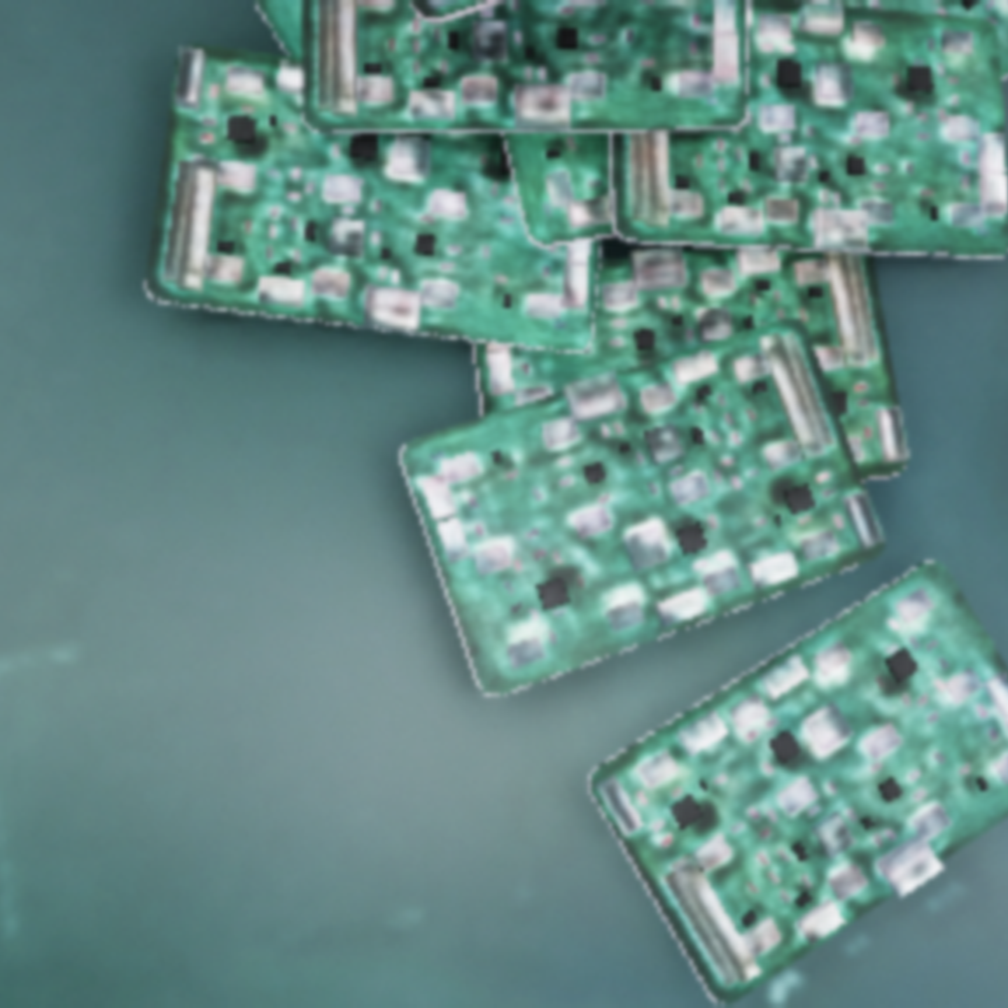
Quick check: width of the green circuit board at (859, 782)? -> 44 mm
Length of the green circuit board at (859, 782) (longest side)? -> 71 mm
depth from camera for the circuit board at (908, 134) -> 218 mm
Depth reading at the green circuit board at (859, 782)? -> 209 mm
